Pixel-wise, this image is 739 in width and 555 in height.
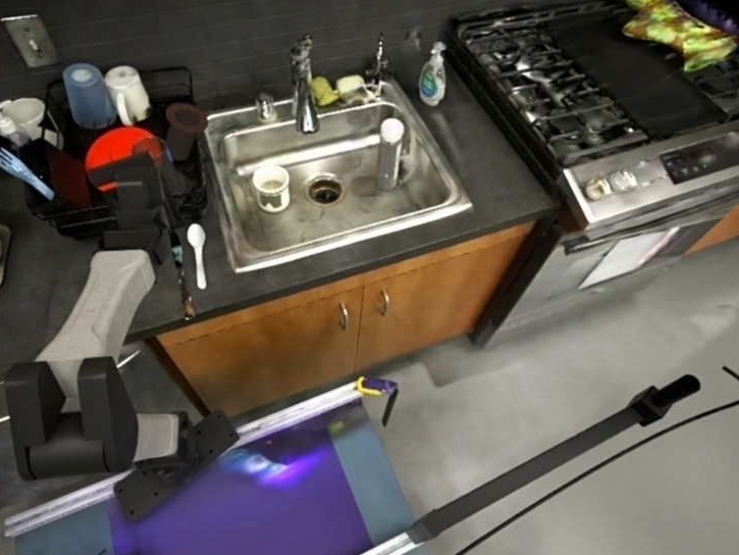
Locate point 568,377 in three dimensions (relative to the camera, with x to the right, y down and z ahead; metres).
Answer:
(0.735, 0.364, 1.836)

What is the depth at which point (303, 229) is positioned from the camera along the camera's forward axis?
120.0cm

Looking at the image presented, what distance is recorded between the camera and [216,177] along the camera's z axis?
3.593 feet

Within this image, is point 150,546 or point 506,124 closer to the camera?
point 150,546

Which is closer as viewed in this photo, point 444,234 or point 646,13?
point 444,234

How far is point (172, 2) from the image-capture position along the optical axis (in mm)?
1009

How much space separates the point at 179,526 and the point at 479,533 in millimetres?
1050

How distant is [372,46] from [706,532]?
5.946 feet

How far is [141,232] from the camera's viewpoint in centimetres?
65.1

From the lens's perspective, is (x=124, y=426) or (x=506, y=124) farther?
(x=506, y=124)

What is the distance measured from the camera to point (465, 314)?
160.6cm

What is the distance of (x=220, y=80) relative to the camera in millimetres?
1211

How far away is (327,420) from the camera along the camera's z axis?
929 millimetres

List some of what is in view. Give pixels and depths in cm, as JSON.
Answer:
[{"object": "tap spout", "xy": [305, 119], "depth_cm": 94.7}, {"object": "cabinet door", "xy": [329, 331], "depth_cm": 130.1}]

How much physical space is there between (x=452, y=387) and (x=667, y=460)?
2.475 ft

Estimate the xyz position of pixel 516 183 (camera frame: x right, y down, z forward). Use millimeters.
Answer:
(353, -230, 1151)

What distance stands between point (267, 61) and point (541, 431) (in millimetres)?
1478

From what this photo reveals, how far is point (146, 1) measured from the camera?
988mm
